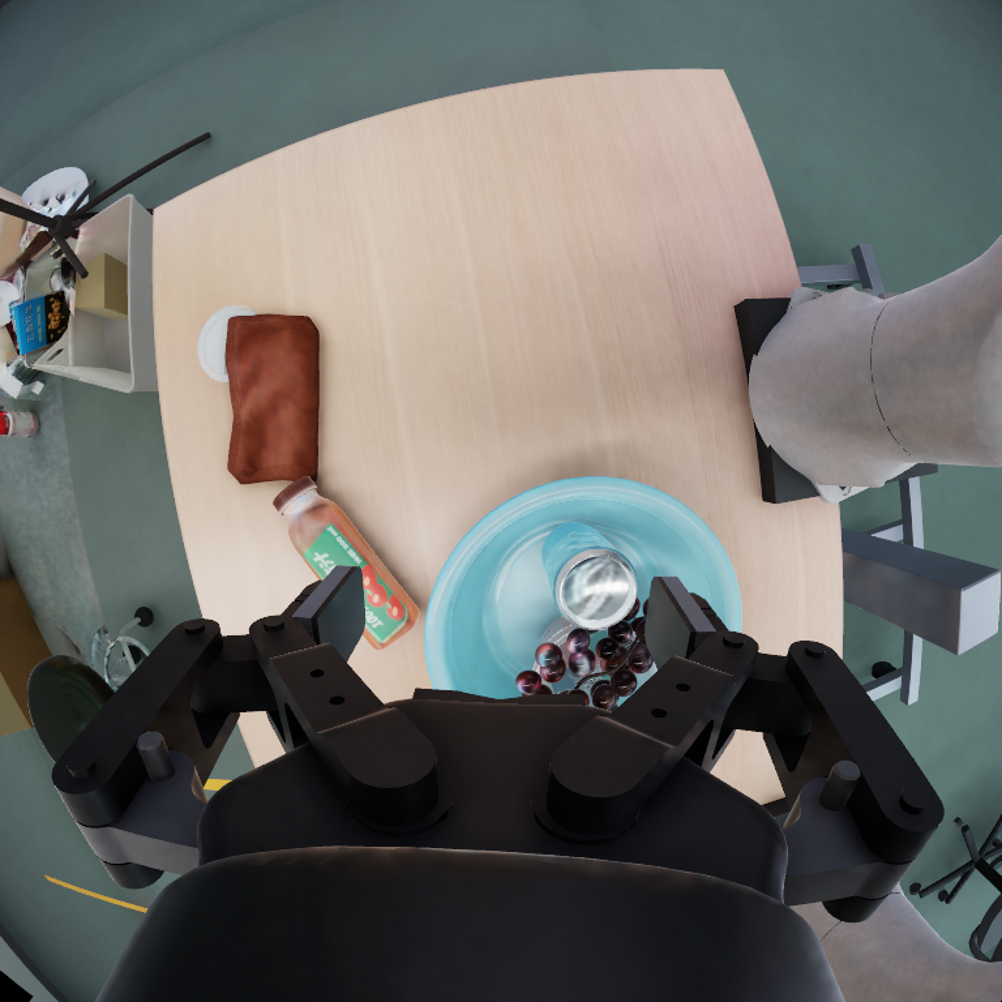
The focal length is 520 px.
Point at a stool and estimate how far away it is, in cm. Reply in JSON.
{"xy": [73, 686], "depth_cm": 72.4}
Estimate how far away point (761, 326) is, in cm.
37.0
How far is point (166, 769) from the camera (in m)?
0.064
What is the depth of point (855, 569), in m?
0.598
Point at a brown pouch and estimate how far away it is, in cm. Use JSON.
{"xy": [260, 395], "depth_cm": 39.4}
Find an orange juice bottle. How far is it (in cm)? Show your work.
Location: (316, 540)
Edge pixels: (295, 499), (401, 636)
Span in pixels = √((401 - 295)² + (636 - 499)²) = 173 px
Physical span ≈ 13.3 cm
Distance = focal length · physical span / span in pixels = 520 · 13.3 / 173 = 40.0 cm
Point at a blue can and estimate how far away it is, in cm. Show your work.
Location: (603, 581)
Edge pixels: (556, 605), (615, 546)
Span in pixels = √((615 - 556)² + (605 - 546)²) = 83 px
Physical span ≈ 5.0 cm
Distance = focal length · physical span / span in pixels = 520 · 5.0 / 83 = 31.3 cm
